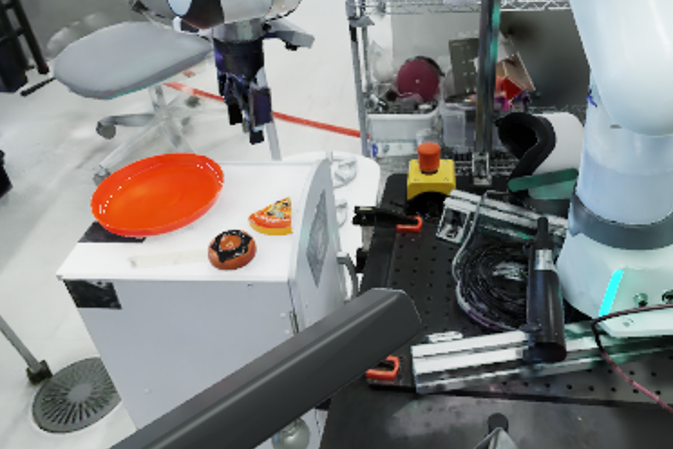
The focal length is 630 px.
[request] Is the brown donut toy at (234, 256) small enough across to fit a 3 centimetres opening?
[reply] no
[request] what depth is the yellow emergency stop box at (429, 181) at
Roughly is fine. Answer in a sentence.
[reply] Along the camera's viewing axis, the yellow emergency stop box at (429, 181) is 100 centimetres out.
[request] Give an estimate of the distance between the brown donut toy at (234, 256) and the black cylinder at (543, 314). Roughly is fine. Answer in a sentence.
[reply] Taking depth into account, the brown donut toy at (234, 256) and the black cylinder at (543, 314) are 38 centimetres apart.
